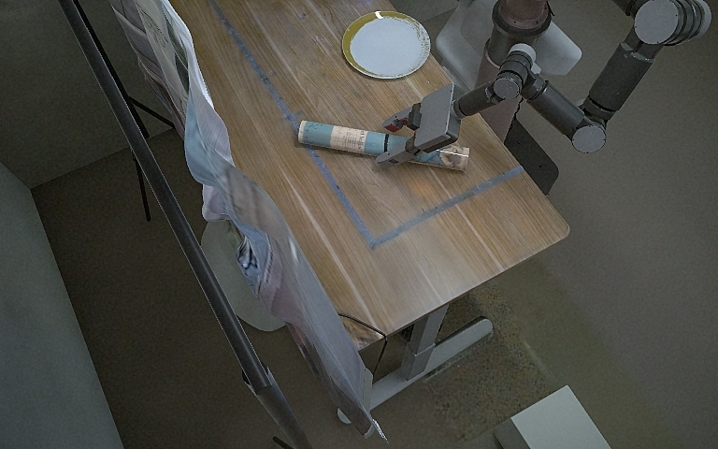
> What's the depth of the white plate seen at 369,37 in this frame? Answer in meters. Format: JSON
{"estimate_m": 1.84}
> Camera-to-point at 241,307 range? Answer in meters. Format: JSON
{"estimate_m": 2.26}
> What's the range from the camera to the point at 79,252? Answer in meters. Format: JSON
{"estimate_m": 2.48}
> Are the camera and the point at 11,424 less than 3.1 m apart? Format: JSON
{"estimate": true}
> Going by depth from the camera, is the point at 592,412 the nearer one relative to the point at 46,218? Format: JSON
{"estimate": true}
> Estimate the distance between the camera and the point at 33,264. Answer in meters. Format: JSON
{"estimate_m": 2.18}
> Checking: how far is the point at 33,264 from the white plate seen at 369,37? Answer in meters. Format: JSON
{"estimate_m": 1.43}
